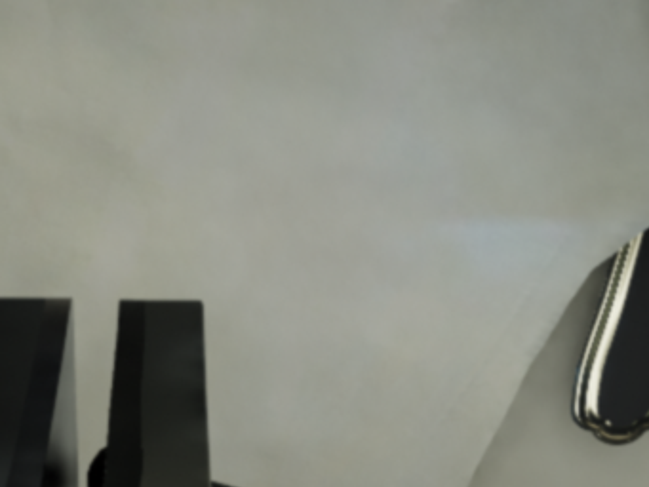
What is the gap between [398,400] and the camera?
280mm

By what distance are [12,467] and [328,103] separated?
0.161m

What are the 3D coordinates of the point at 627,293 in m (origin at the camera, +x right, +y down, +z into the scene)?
(0.057, 0.009, 0.272)

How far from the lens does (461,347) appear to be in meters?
0.274

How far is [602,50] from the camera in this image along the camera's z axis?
246 millimetres

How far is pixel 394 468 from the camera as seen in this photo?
0.287 meters

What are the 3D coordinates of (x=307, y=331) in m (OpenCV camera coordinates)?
(-0.003, 0.017, 0.271)

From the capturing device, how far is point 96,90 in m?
0.247

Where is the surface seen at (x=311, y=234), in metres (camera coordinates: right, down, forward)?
(-0.003, -0.002, 0.261)

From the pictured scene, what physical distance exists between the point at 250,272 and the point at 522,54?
65 millimetres

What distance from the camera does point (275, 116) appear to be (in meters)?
0.251

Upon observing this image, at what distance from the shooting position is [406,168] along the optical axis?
0.255 metres

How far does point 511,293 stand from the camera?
26.7 cm

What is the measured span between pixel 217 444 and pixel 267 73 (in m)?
0.078

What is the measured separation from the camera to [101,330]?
10.53 inches
